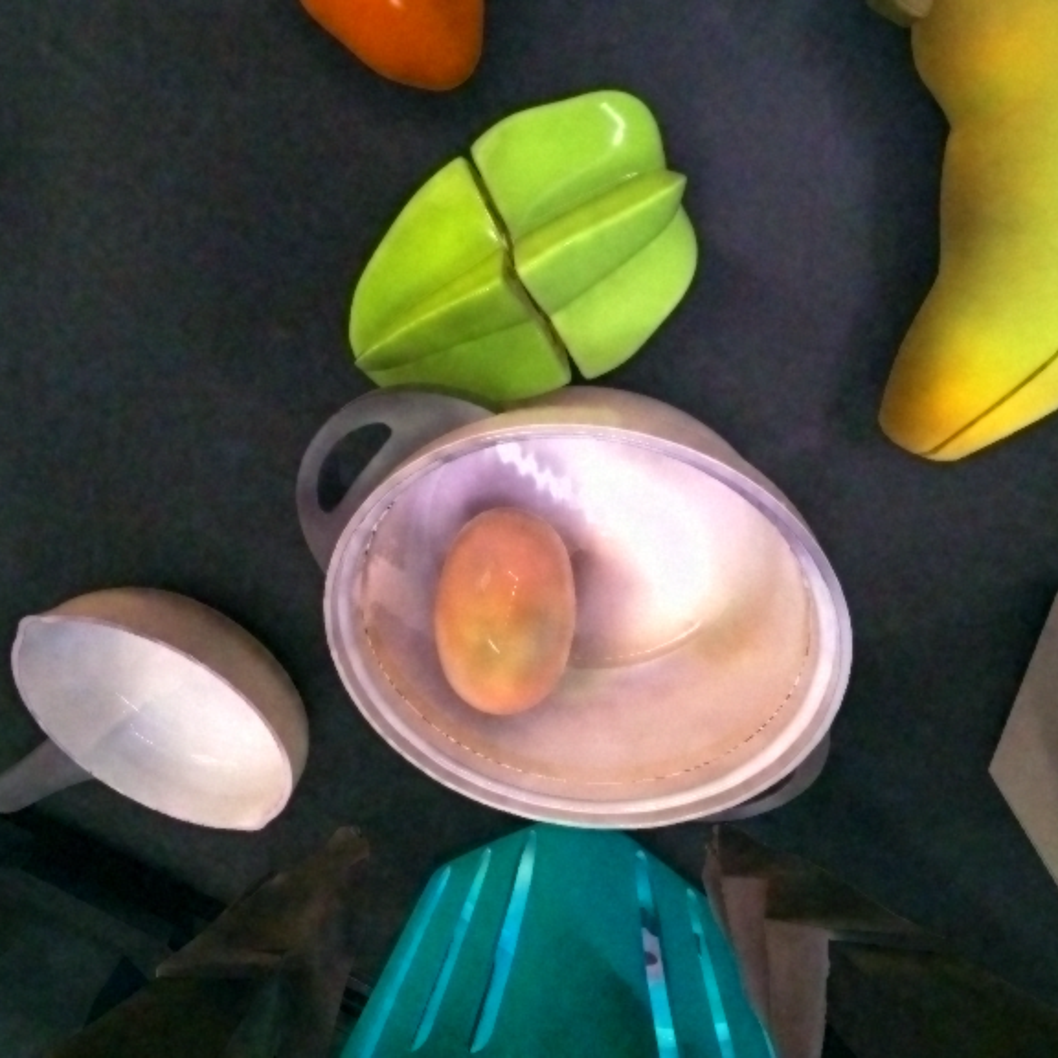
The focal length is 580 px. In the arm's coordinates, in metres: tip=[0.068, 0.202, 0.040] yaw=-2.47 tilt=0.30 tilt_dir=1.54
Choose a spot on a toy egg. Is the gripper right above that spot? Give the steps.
Toy egg: at (509, 561)
Going straight down, the gripper lands at: (578, 528)
Error right in the image ≈ -0.016 m
Error up in the image ≈ 0.007 m (measured in the arm's xy plane; from this camera angle, the point appears below the landing spot)
Image right, in the arm's axes = (cos(yaw), sin(yaw)) = (cos(-2.47), sin(-2.47)) = (-0.783, -0.622)
Image up, in the arm's axes = (-sin(yaw), cos(yaw)) = (0.622, -0.783)
Move = error right × image right + error up × image up = -0.016 × (-0.783, -0.622) + 0.007 × (0.622, -0.783) = (0.017, 0.004) m
Goal = tip + move = (0.068, 0.202) + (0.017, 0.004) = (0.085, 0.206) m
Distance to move = √(0.017² + 0.004²) = 0.017 m
Lined up (within 0.02 m)? 0.017 < 0.02, so yes
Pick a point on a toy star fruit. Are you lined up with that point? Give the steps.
Toy star fruit: at (581, 164)
Going straight down, the gripper lands at: (578, 528)
Error right in the image ≈ -0.005 m
Error up in the image ≈ 0.091 m
Image right, in the arm's axes = (cos(yaw), sin(yaw)) = (cos(-2.47), sin(-2.47)) = (-0.783, -0.622)
Image up, in the arm's axes = (-sin(yaw), cos(yaw)) = (0.622, -0.783)
Move = error right × image right + error up × image up = -0.005 × (-0.783, -0.622) + 0.091 × (0.622, -0.783) = (0.061, -0.068) m
Goal = tip + move = (0.068, 0.202) + (0.061, -0.068) = (0.129, 0.134) m
Distance to move = √(0.061² + (-0.068)²) = 0.091 m
Lined up (within 0.02 m)? 0.091 ≥ 0.02, so no
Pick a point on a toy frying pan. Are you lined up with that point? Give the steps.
Toy frying pan: at (118, 709)
Going straight down, the gripper lands at: (578, 528)
Error right in the image ≈ -0.196 m
Error up in the image ≈ -0.114 m
Image right, in the arm's axes = (cos(yaw), sin(yaw)) = (cos(-2.47), sin(-2.47)) = (-0.783, -0.622)
Image up, in the arm's axes = (-sin(yaw), cos(yaw)) = (0.622, -0.783)
Move = error right × image right + error up × image up = -0.196 × (-0.783, -0.622) + (-0.114) × (0.622, -0.783) = (0.083, 0.211) m
Goal = tip + move = (0.068, 0.202) + (0.083, 0.211) = (0.151, 0.413) m
Distance to move = √(0.083² + 0.211²) = 0.227 m
Lined up (within 0.02 m)? 0.227 ≥ 0.02, so no
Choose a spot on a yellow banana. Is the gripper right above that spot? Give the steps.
Yellow banana: at (1051, 274)
Going straight down, the gripper lands at: (578, 528)
Error right in the image ≈ 0.075 m
Error up in the image ≈ 0.076 m
Image right, in the arm's axes = (cos(yaw), sin(yaw)) = (cos(-2.47), sin(-2.47)) = (-0.783, -0.622)
Image up, in the arm's axes = (-sin(yaw), cos(yaw)) = (0.622, -0.783)
Move = error right × image right + error up × image up = 0.075 × (-0.783, -0.622) + 0.076 × (0.622, -0.783) = (-0.011, -0.106) m
Goal = tip + move = (0.068, 0.202) + (-0.011, -0.106) = (0.057, 0.096) m
Distance to move = √((-0.011)² + (-0.106)²) = 0.107 m
Lined up (within 0.02 m)? 0.107 ≥ 0.02, so no
